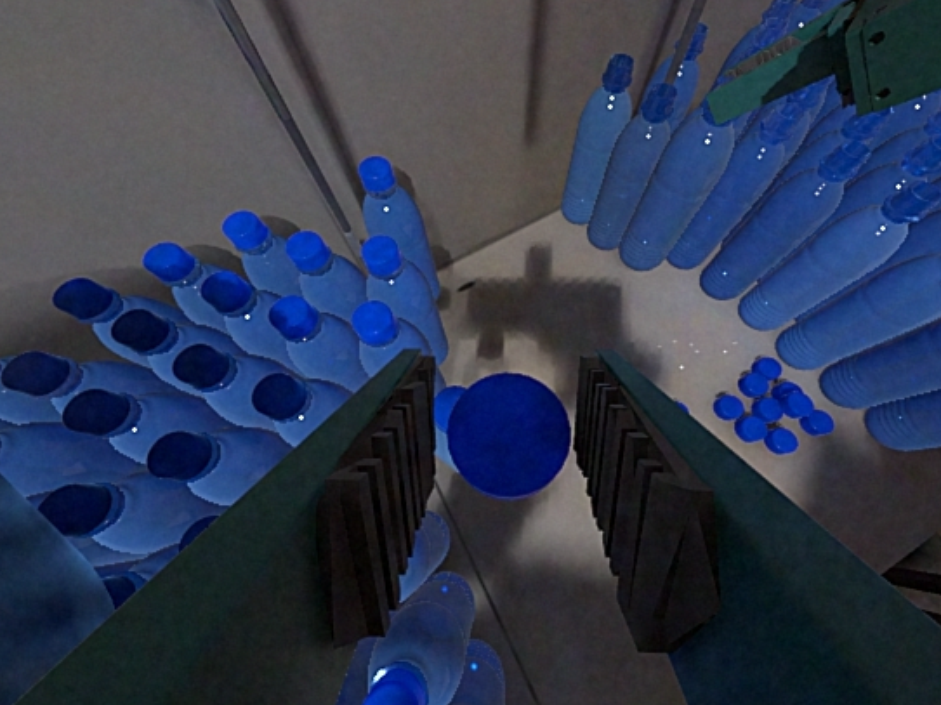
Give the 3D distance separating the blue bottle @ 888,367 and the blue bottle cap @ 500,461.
18.8 inches
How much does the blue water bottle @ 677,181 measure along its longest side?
6.5 inches
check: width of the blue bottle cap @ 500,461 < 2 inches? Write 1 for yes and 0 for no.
1
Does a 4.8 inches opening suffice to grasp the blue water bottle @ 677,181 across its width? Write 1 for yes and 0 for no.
1
